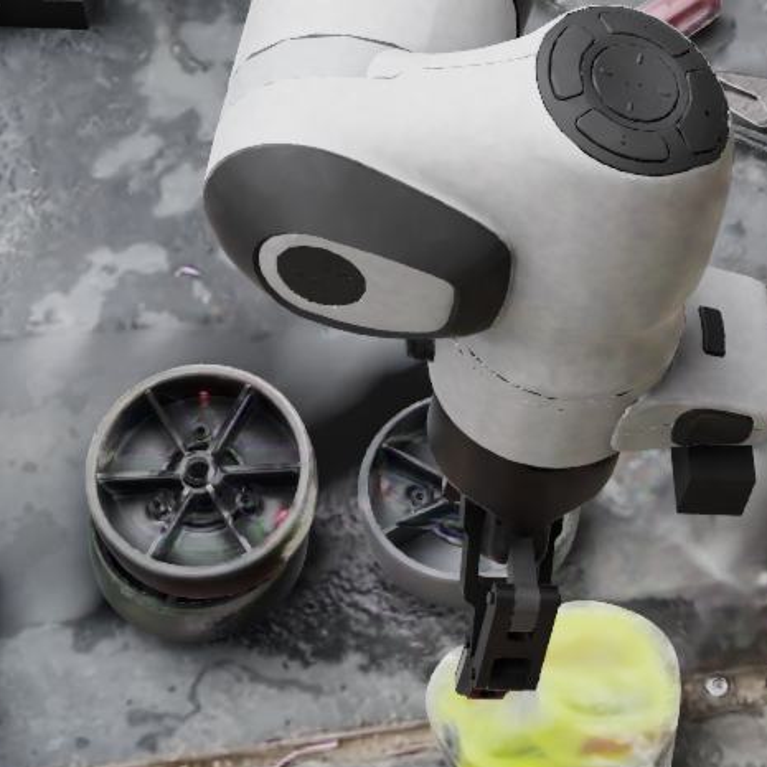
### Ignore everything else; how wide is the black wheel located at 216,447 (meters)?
0.11 m

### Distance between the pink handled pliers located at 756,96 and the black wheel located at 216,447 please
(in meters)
0.36 m

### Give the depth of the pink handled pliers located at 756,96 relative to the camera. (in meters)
2.05 m

